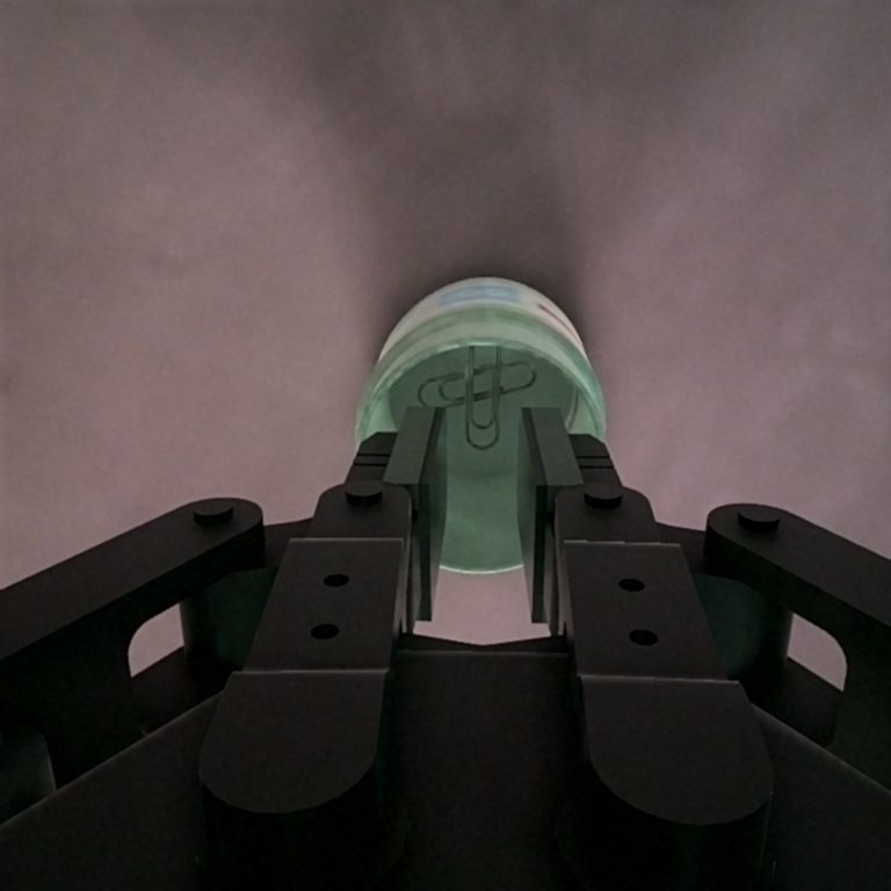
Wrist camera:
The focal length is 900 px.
distance from fingertips to the spot at (x=723, y=130) (inches): 3.6
side offset from the gripper to the spot at (x=531, y=321) (inches; count left as positive): -0.3
distance, fingertips to the paper clip at (x=497, y=378) (inches): 1.9
hand-cam up/down offset from the gripper's centerline to the spot at (x=174, y=163) (inches; positive means down): -1.9
the spot at (x=174, y=163) horizontal offset from tool tip (inches; use signs: + is left): 2.6
